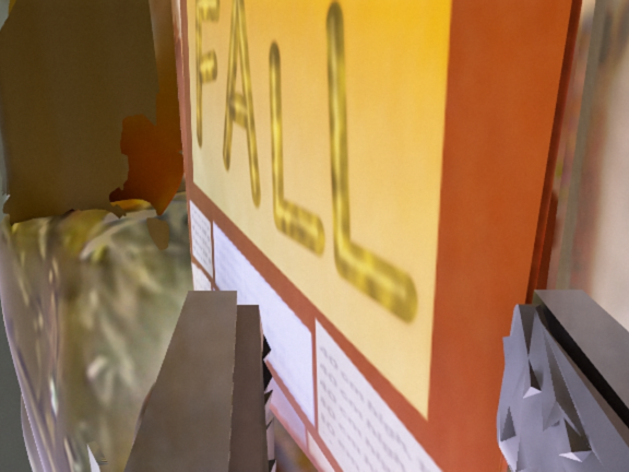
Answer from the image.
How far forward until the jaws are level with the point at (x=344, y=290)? Approximately 7.0 centimetres.
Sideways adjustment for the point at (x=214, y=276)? For the point at (x=214, y=276): 2.5 centimetres left.
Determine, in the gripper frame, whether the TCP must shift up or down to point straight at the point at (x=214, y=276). The gripper should go down.
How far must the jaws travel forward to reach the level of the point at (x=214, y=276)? 17.3 centimetres along the approach axis.
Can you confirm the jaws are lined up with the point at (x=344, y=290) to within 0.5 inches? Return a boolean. False
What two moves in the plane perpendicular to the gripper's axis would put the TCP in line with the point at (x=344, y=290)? The gripper should go 0.5 centimetres right and 2.5 centimetres down.
